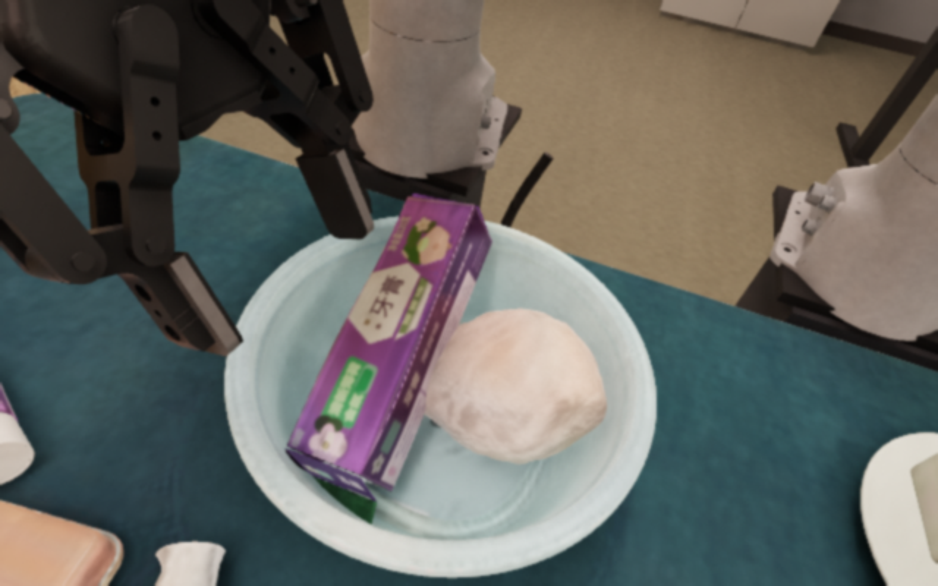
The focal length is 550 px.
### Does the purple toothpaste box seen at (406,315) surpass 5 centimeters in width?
Yes

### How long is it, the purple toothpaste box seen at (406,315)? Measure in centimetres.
It's about 20.1 centimeters long.

